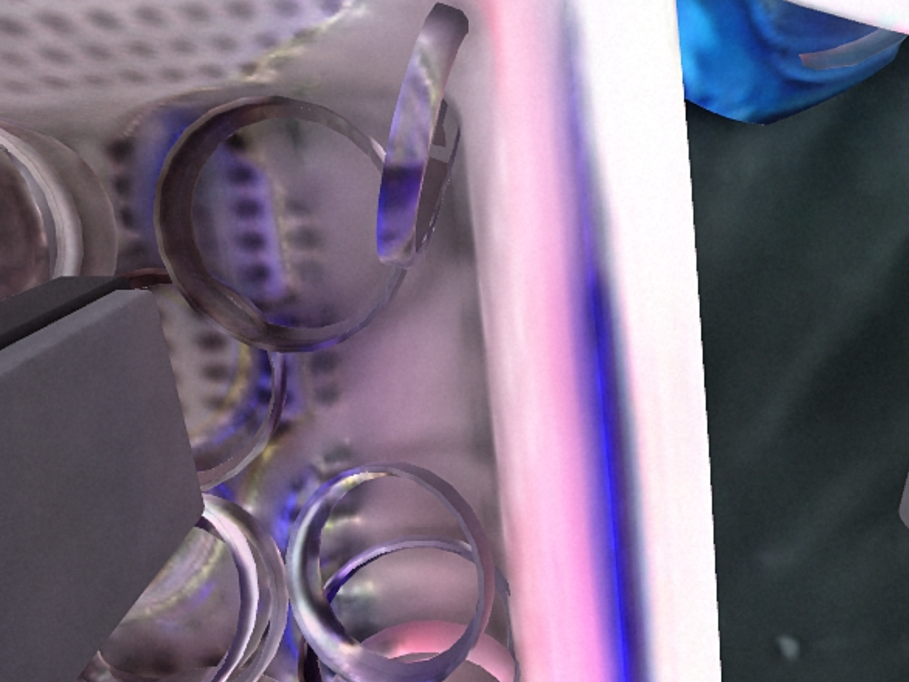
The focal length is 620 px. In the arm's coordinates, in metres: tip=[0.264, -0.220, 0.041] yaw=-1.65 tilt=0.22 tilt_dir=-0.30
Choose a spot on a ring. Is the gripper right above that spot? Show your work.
Ring: at (432, 56)
Going straight down, the gripper lands at: (532, 308)
Error right in the image ~ -0.021 m
Error up in the image ~ 0.052 m
Image right, in the arm's axes = (cos(yaw), sin(yaw)) = (cos(-1.65), sin(-1.65)) = (-0.079, -0.997)
Image up, in the arm's axes = (-sin(yaw), cos(yaw)) = (0.997, -0.079)
Move = error right * image right + error up * image up = -0.021 * (-0.079, -0.997) + 0.052 * (0.997, -0.079) = (0.054, 0.017) m
Target = tip + move = (0.264, -0.220) + (0.054, 0.017) = (0.318, -0.203) m
Length of the move = sqrt(0.054**2 + 0.017**2) = 0.057 m
Lined up (within 0.02 m)? 0.057 >= 0.02, so no
